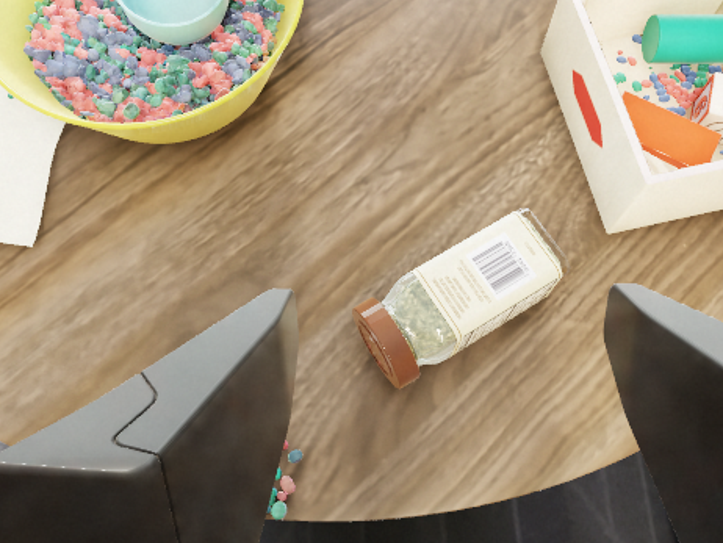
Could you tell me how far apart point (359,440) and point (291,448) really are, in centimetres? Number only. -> 3.5
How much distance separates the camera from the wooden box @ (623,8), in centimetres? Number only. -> 39.8
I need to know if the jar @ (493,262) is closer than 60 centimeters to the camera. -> Yes
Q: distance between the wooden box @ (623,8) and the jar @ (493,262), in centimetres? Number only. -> 19.0
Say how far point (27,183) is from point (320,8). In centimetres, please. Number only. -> 20.9
